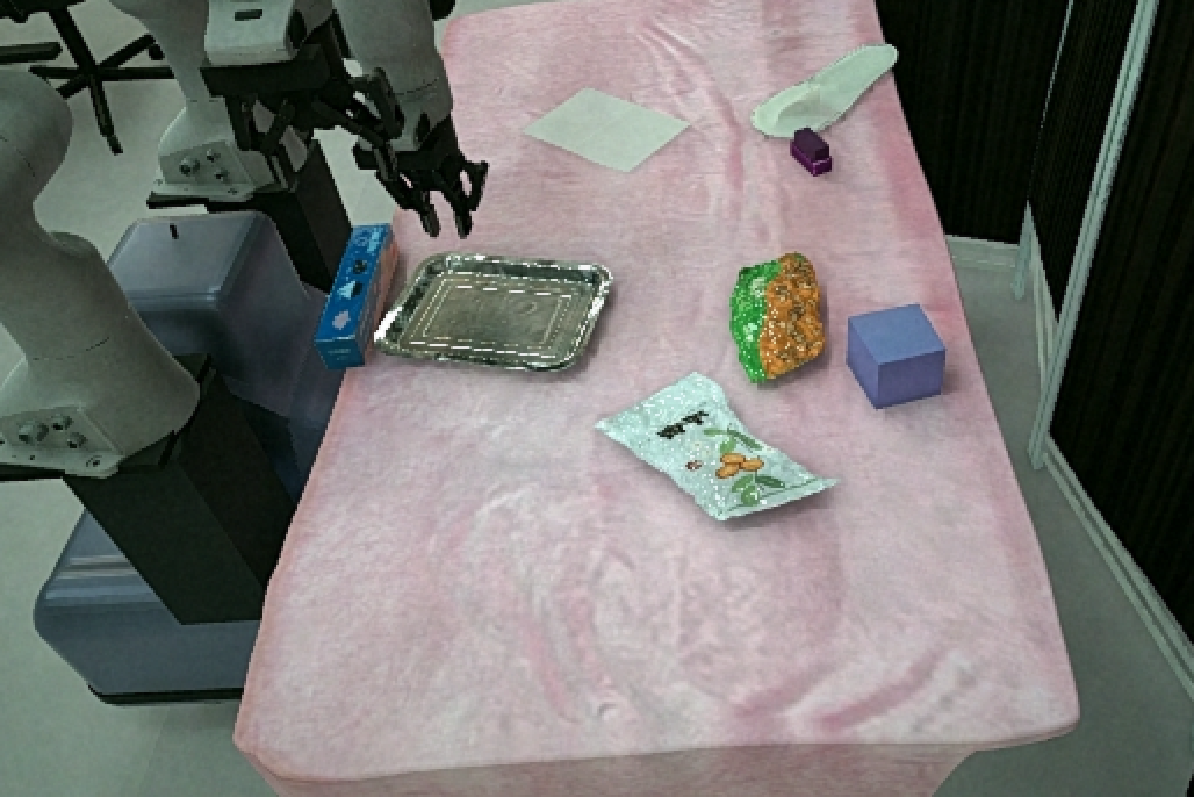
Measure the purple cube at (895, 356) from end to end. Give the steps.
Physical span ≈ 10.3 cm
Edge pixels: (886, 309), (905, 404)
Apparent span = √((905 - 886)² + (404 - 309)²) = 97 px
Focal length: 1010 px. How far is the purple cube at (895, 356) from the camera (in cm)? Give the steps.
Distance = focal length · physical span / apparent span = 1010 · 10.3 / 97 = 107.2 cm
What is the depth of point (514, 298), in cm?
124.5
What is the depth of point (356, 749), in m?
0.847
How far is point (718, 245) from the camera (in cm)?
129.1
